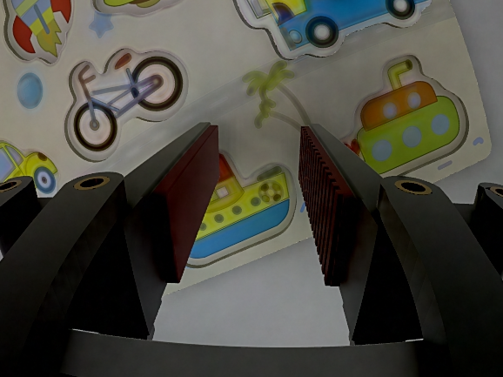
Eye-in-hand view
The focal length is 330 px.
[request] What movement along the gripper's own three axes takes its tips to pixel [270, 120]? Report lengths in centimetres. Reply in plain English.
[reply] 0.5 centimetres right, 0.9 centimetres up and 2.2 centimetres forward in the gripper frame.
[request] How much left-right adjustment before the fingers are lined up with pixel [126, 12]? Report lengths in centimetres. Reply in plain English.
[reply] 5.9 centimetres left, more or less.
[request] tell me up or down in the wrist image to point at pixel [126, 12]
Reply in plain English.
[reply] Up, toward pixel [126, 12].
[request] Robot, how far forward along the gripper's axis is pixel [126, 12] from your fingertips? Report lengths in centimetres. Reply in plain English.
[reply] 2.3 centimetres or so.
